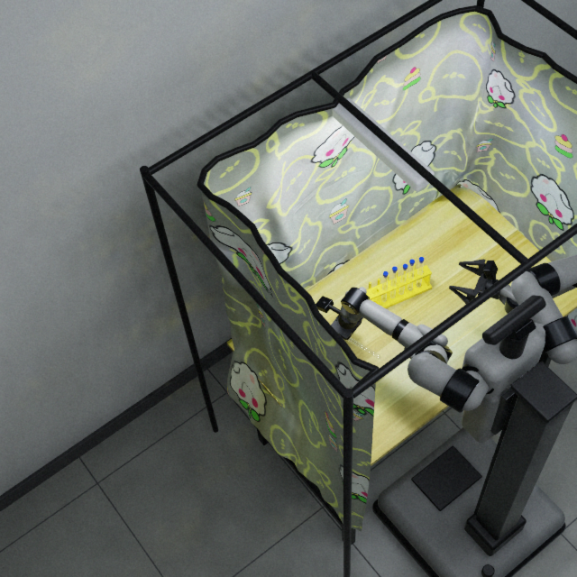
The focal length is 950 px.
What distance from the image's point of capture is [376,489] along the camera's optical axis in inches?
137.98

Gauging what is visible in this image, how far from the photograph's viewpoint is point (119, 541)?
3448 millimetres

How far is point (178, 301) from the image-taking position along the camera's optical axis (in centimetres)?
285.6

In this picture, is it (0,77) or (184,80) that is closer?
(0,77)

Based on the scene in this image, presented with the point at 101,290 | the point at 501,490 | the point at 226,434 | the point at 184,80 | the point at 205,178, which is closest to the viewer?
the point at 205,178

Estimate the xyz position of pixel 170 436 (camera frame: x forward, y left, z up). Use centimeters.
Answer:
(366.0, 45.2, -57.0)

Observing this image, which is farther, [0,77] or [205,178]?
[205,178]

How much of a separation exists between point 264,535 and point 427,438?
0.71 metres

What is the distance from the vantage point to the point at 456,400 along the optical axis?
91.94 inches

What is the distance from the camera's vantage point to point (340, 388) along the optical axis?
201.5cm

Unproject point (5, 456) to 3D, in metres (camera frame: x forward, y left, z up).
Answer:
(3.326, 0.987, -0.587)

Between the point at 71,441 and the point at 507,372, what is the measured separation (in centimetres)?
183.2

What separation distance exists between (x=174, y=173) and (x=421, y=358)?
38.53 inches

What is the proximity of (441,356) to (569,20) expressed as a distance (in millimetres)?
1974

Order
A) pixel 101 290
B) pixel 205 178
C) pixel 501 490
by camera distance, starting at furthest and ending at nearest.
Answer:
1. pixel 101 290
2. pixel 501 490
3. pixel 205 178

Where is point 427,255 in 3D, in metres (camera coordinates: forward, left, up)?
(3.161, -0.462, 0.109)

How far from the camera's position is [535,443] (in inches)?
96.18

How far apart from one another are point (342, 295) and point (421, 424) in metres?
0.51

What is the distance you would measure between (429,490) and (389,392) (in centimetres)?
57.4

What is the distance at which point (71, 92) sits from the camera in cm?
237.8

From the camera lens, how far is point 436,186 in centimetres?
229.7

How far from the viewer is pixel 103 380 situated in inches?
133.53

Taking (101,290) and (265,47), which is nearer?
(265,47)
